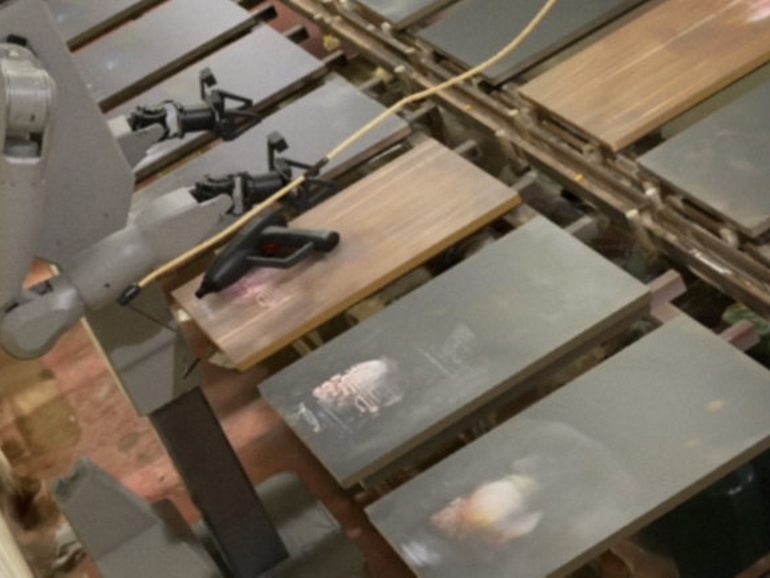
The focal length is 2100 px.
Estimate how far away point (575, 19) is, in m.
4.538
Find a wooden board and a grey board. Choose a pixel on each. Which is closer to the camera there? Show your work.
Wooden board: at (437, 216), depth: about 403.6 cm
Grey board: at (619, 451), depth: about 318.2 cm
Comparison: 318.2 < 403.6
Answer: grey board
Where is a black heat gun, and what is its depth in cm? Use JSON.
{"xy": [254, 244], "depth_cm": 412.8}
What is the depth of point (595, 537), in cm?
302.6
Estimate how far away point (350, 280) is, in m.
3.959
